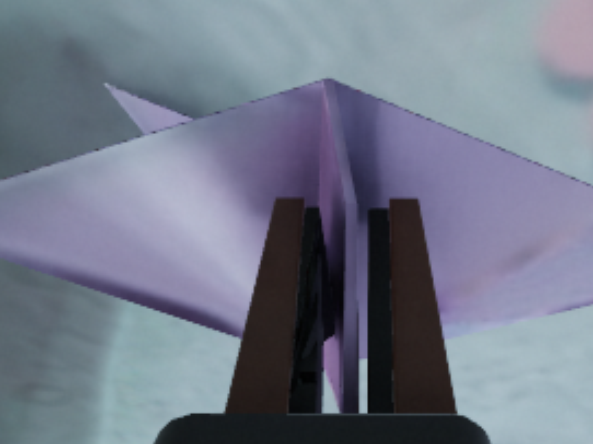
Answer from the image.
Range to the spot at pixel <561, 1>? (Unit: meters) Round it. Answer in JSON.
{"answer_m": 0.21}
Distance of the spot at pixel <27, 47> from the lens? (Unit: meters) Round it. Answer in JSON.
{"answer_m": 0.23}
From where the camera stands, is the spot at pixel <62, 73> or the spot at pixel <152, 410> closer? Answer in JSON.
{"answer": "spot at pixel <62, 73>"}
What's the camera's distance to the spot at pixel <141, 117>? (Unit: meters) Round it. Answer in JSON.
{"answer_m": 0.25}
